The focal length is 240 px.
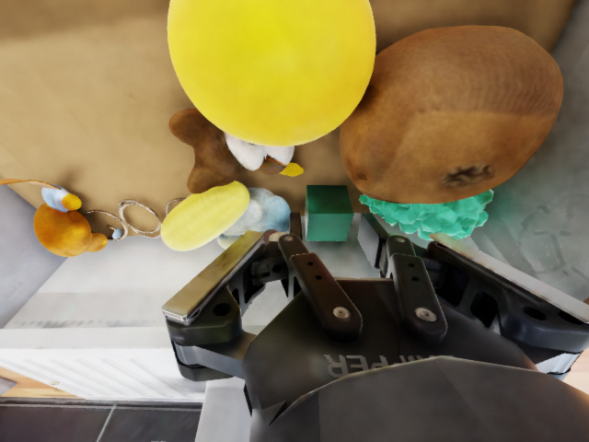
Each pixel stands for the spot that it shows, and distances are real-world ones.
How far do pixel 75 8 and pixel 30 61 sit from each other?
3.9 centimetres

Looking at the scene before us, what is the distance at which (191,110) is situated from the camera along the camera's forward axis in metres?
0.116

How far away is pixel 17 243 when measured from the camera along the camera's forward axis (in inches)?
6.49

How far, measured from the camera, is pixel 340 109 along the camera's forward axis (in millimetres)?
75

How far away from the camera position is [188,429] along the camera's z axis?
0.187 m

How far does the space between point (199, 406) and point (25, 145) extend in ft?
0.745

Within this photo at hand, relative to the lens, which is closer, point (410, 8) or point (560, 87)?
point (560, 87)

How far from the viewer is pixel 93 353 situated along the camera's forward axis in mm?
129

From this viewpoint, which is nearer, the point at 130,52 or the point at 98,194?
the point at 130,52

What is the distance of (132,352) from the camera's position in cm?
12.6

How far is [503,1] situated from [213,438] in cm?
23.3

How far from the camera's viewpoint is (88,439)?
0.613ft

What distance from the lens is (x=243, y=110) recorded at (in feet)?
0.228

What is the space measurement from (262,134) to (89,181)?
0.156m

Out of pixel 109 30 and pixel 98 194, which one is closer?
pixel 109 30

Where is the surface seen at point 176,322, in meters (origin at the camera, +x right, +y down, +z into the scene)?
(-0.037, 0.031, 0.071)

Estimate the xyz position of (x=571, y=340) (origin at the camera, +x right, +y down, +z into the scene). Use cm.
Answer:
(8.3, 3.6, 7.5)
